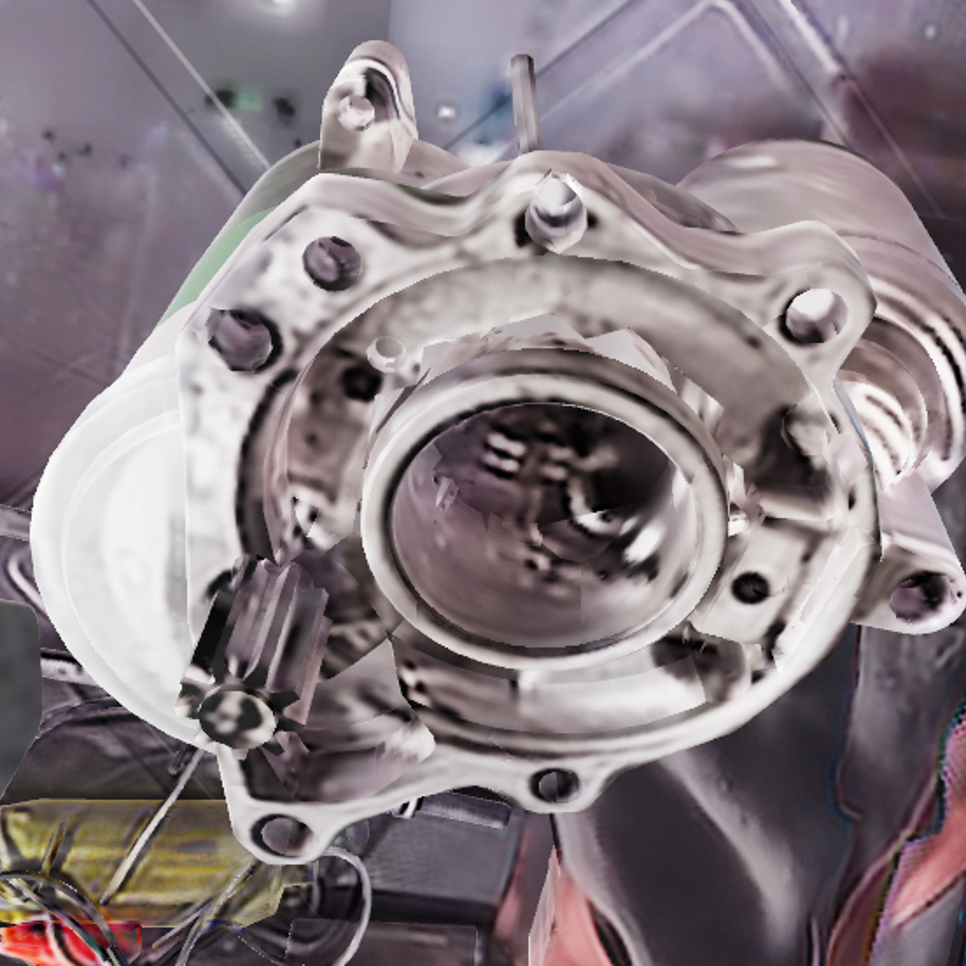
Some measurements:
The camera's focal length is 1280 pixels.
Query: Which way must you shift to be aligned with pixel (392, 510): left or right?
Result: Left
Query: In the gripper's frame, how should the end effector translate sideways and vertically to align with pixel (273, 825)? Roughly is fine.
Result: Left 3 cm / down 5 cm
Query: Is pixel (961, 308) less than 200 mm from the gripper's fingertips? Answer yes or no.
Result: Yes
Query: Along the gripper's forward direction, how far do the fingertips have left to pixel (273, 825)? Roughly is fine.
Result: 7 cm
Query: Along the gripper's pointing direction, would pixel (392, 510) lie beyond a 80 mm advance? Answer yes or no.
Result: No
